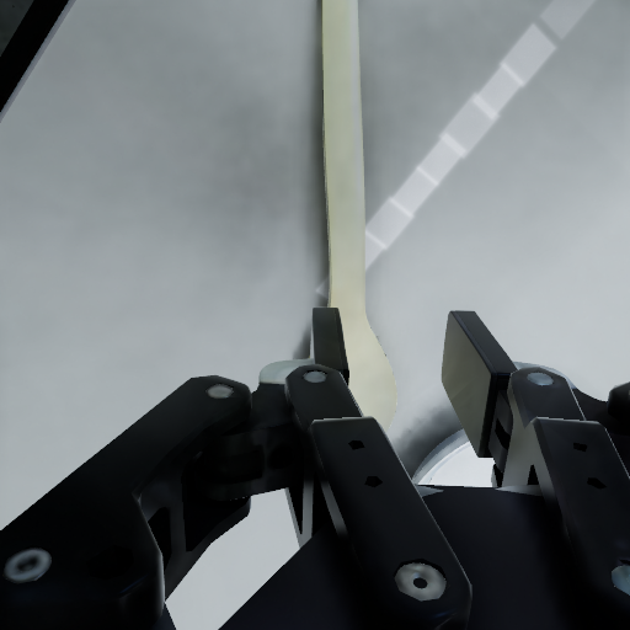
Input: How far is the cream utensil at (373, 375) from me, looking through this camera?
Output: 0.225 m
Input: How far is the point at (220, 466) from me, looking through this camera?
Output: 0.122 m
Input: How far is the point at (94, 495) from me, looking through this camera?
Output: 0.091 m
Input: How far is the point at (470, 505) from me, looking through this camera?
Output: 0.097 m
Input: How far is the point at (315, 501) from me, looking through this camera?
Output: 0.104 m
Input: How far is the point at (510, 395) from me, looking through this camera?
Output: 0.128 m
